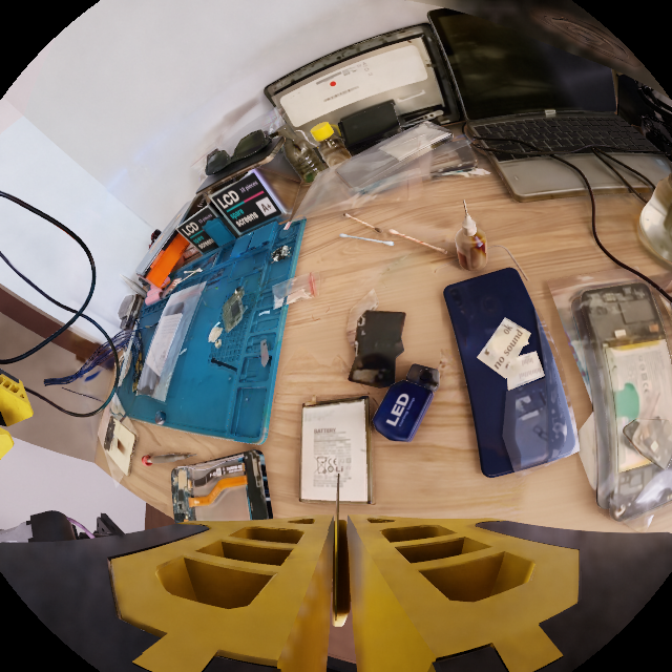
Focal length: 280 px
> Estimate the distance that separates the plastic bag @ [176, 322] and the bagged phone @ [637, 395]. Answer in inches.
20.8 inches
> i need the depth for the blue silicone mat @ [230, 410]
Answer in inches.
10.7 inches
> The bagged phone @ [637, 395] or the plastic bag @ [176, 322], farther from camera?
The plastic bag
